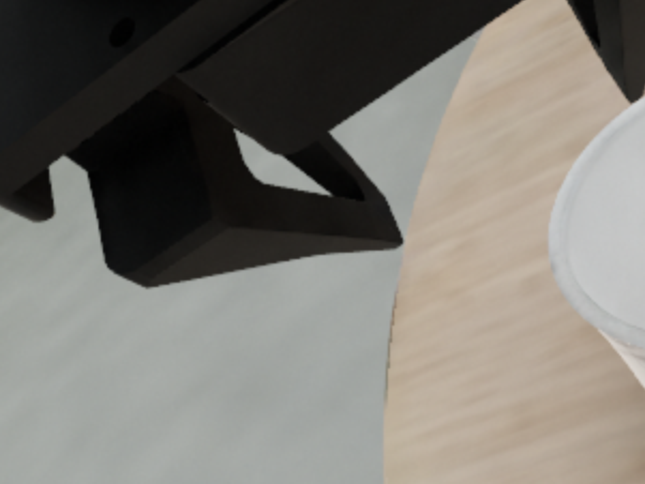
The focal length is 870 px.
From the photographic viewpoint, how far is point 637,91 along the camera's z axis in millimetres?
167

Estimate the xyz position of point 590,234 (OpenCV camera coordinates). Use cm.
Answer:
(7.6, -0.2, 24.1)

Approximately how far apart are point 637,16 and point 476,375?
239 mm

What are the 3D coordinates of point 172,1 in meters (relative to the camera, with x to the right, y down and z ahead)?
(-0.017, -0.027, 0.099)

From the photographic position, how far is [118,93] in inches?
4.08

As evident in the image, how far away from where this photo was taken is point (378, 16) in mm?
106

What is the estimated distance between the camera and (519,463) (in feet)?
1.028

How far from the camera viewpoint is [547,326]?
1.119ft

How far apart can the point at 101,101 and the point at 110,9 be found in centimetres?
1.1

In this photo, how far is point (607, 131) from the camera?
0.785 feet

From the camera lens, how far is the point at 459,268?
1.278 feet

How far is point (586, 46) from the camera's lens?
0.424 m

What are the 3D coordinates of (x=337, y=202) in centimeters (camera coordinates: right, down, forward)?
(0.3, -0.8, 17.0)

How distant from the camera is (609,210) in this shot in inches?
9.73

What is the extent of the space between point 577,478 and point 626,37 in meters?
0.203
